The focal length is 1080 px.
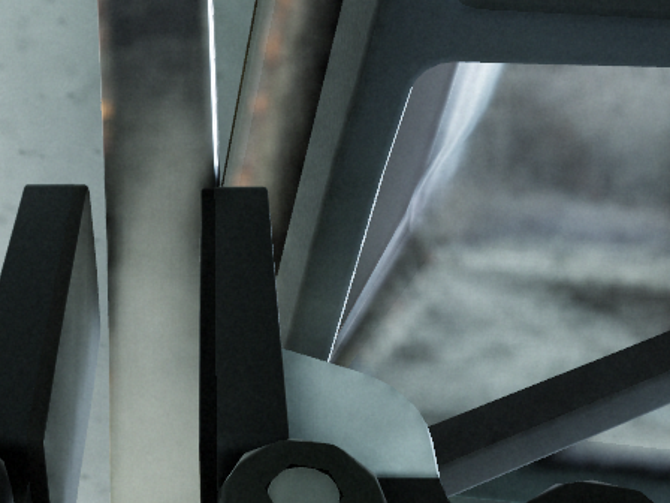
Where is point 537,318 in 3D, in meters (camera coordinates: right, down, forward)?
(0.048, 0.016, 0.266)

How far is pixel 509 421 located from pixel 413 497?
12.3cm

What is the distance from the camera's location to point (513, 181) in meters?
0.26

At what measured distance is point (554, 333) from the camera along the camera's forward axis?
26.6 cm

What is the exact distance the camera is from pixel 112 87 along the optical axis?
0.339 ft

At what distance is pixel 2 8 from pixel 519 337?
0.466 feet

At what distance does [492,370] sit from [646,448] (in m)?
0.04

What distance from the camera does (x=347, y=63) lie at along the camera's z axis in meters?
0.16

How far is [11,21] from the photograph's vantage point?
19.2cm

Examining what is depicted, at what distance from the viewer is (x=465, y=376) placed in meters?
0.26

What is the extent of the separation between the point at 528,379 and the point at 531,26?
0.416 feet

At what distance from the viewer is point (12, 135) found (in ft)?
0.68

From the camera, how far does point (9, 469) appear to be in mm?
83

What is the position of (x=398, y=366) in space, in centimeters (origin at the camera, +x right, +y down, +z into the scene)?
(1.4, 2.6, 25.4)

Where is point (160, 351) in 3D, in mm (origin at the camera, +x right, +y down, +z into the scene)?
(-20, 12, 125)

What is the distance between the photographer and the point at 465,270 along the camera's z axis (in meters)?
0.27

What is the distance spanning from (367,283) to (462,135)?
4.1 centimetres
